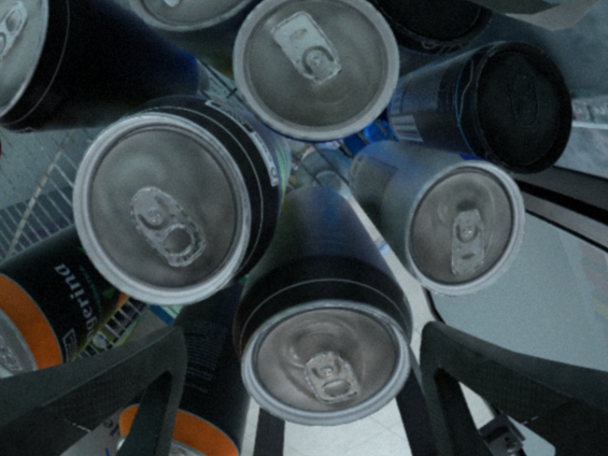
Judging by eye, the spot at 264,223 is 9.1 cm from the camera.
Along the viewing axis, the spot at 209,356 lies beyond the spot at 146,411 by 9.0 cm.
The distance between the lens and the spot at 220,3 is 8.4 cm.
Comparing how far the spot at 390,129 and the spot at 124,160 are from the camera, the nearer is the spot at 124,160.
The distance between the camera and the spot at 471,444 comes out to 6.4 cm.
The straight-line distance between the spot at 209,356 and the spot at 264,223 is 10.6 cm.
